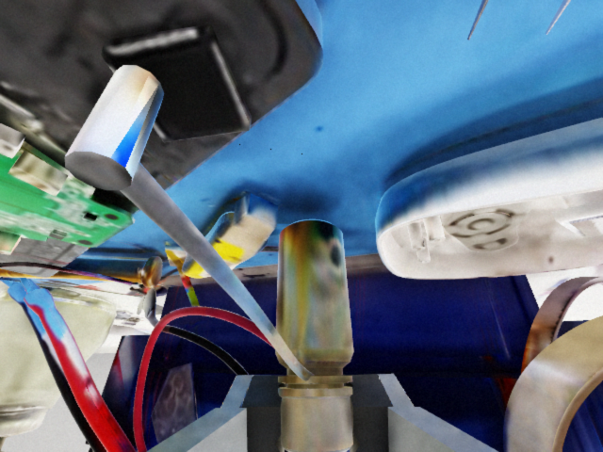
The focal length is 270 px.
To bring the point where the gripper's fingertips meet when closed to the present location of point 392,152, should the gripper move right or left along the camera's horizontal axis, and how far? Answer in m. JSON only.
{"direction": "right", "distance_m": 0.021}

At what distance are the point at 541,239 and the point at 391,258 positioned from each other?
5.6cm

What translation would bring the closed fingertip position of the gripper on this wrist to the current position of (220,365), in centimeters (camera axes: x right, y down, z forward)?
(-5.0, 2.8, 7.1)

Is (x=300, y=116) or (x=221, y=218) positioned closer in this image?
(x=300, y=116)

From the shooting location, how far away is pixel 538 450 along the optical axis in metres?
0.08

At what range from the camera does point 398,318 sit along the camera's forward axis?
13.6 cm

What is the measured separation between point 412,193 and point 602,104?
43 millimetres

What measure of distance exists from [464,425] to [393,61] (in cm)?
13.1

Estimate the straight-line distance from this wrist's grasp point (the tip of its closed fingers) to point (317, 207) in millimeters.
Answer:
61

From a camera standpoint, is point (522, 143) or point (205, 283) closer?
point (522, 143)

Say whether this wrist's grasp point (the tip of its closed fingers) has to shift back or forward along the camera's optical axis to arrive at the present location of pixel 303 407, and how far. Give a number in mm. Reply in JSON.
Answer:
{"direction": "back", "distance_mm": 20}

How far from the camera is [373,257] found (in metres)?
0.14

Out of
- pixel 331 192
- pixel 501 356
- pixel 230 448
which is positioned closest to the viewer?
pixel 230 448

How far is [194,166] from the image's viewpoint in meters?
0.06

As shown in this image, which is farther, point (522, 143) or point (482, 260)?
point (482, 260)

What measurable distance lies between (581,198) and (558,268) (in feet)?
0.10

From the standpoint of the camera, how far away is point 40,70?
0.138 ft

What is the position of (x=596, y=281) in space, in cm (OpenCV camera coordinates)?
(11.8, 2.2, 10.7)

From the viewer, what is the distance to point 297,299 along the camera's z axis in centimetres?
7.3

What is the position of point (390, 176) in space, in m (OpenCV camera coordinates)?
(0.027, -0.015, 0.082)

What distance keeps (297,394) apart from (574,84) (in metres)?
0.09

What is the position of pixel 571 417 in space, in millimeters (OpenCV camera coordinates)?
(78, 55, 78)

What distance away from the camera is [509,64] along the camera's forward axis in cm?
5.3

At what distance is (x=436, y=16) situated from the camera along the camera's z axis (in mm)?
46

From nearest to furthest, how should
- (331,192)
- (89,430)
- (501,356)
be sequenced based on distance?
(331,192) < (501,356) < (89,430)

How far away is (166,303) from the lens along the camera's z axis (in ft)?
0.61

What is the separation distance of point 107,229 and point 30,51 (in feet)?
0.16
